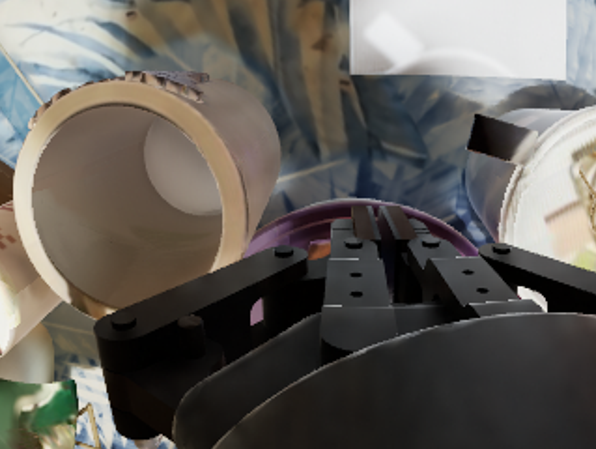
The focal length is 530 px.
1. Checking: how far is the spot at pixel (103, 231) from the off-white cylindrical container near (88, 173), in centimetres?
It comes to 3.0 centimetres.
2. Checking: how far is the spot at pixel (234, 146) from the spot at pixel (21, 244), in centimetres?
It comes to 10.5 centimetres.
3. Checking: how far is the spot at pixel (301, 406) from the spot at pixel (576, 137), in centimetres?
It comes to 22.9 centimetres.
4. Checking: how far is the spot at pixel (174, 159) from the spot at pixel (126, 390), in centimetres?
It comes to 25.4 centimetres.
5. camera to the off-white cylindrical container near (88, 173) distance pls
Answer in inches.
Around 9.8 inches.
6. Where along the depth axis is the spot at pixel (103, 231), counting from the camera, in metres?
Somewhere near 0.254 metres.
